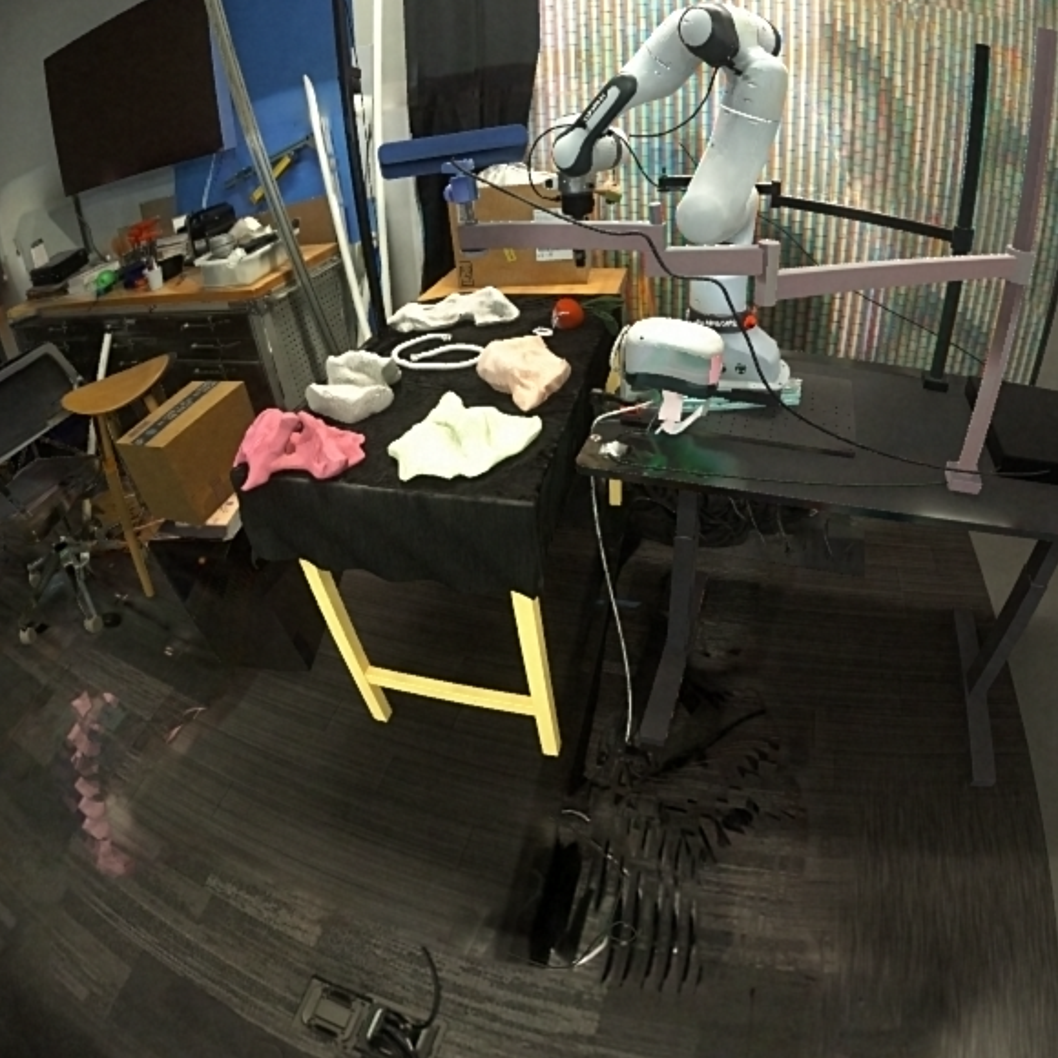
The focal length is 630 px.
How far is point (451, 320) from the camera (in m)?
1.577
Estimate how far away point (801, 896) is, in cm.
112.2
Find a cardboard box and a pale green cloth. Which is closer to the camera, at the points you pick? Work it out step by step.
Cardboard box: pixel (188, 456), depth ≈ 135.6 cm
Pale green cloth: pixel (455, 436), depth ≈ 110.6 cm
Compare the depths: 110.6 < 135.6
Closer: pale green cloth
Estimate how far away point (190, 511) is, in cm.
137.7
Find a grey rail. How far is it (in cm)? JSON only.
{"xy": [239, 101], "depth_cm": 154.9}
